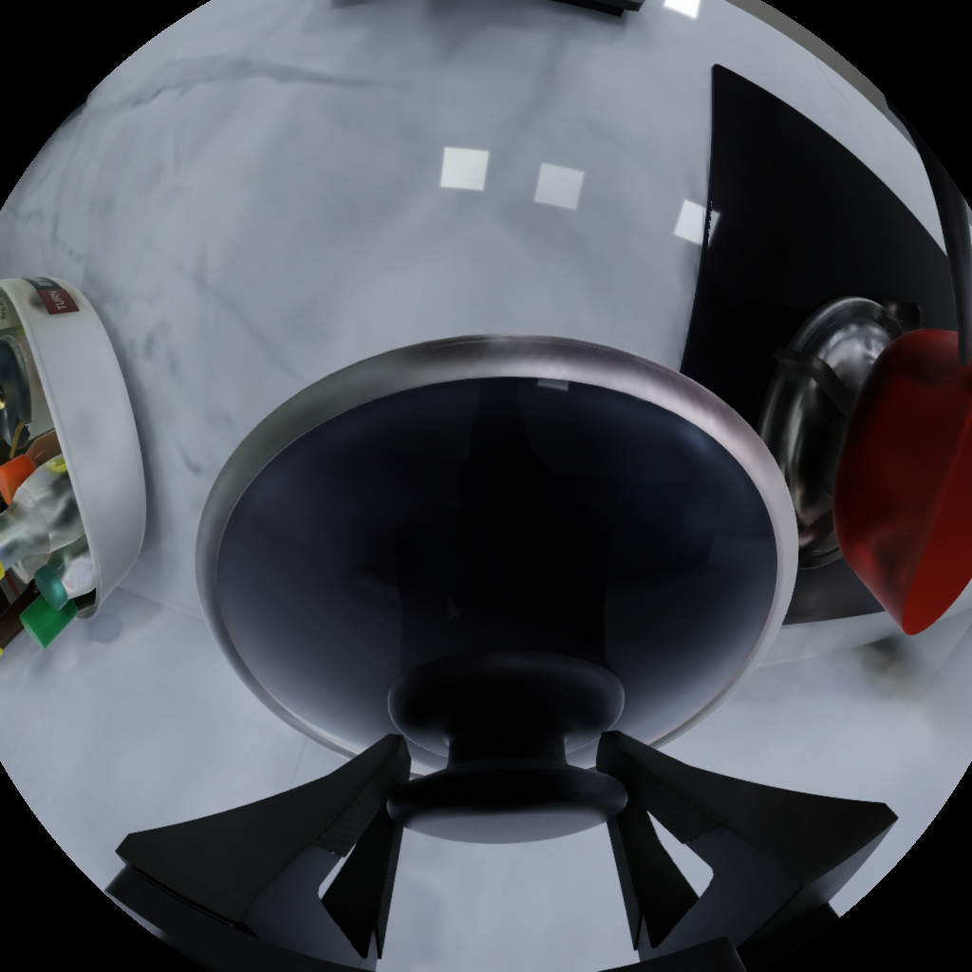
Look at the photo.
fingers-to-round white spice tray at <120, 521> vertical offset, gripper frame: 45 mm up
tip-to-stove burner at <818, 317> offset: 212 mm to the right / 181 mm up / 87 mm forward
left or right from the fingertips to the round white spice tray at <120, 521>: left
remaining fingertip advance to the round white spice tray at <120, 521>: 96 mm
